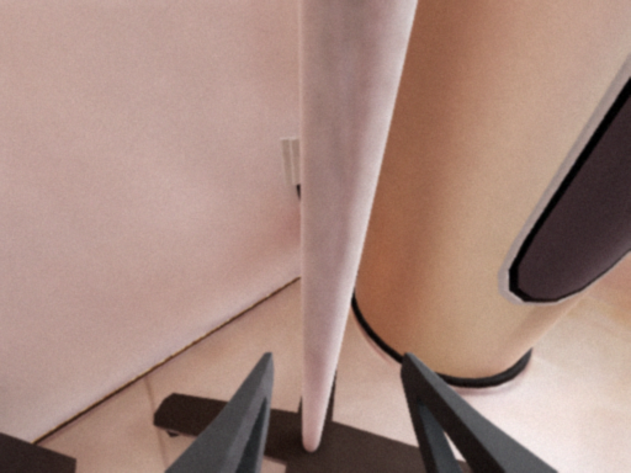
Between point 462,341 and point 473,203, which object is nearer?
point 473,203

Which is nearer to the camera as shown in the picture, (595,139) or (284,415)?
(595,139)

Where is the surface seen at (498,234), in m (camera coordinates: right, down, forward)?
(0.197, -0.002, 0.232)

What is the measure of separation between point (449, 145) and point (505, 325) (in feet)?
0.85

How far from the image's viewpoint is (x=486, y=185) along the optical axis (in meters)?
0.22

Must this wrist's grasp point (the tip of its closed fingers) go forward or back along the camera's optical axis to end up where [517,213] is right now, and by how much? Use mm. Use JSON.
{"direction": "forward", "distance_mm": 120}

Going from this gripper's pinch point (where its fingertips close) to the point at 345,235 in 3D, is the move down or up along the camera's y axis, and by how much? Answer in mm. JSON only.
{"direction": "up", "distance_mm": 55}

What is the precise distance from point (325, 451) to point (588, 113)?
429mm

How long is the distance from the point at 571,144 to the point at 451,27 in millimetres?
140

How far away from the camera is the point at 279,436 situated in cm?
28.9

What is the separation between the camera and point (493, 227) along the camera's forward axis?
0.23m

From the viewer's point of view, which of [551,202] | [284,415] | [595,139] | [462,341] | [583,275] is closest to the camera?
[595,139]

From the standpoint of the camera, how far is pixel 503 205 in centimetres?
21.6

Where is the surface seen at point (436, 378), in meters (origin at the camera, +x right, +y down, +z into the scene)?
(0.042, 0.049, 0.074)

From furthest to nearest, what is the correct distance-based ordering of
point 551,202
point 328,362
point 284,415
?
point 284,415
point 551,202
point 328,362

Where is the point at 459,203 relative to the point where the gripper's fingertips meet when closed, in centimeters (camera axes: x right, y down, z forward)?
(14.9, -9.1, 14.4)

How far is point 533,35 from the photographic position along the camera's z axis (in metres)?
0.16

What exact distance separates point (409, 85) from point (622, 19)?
13.9cm

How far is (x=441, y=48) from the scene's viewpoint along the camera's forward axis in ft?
0.65

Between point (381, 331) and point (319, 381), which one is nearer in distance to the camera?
point (319, 381)

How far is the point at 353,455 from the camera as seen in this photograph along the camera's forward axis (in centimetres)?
27.4

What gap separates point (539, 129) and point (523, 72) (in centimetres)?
4.7

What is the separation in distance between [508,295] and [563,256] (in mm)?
68

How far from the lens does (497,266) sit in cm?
25.1

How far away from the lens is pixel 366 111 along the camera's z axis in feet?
0.14

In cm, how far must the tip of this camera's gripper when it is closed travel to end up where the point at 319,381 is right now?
4.7

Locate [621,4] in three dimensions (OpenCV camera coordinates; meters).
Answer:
(0.190, -0.144, 0.134)
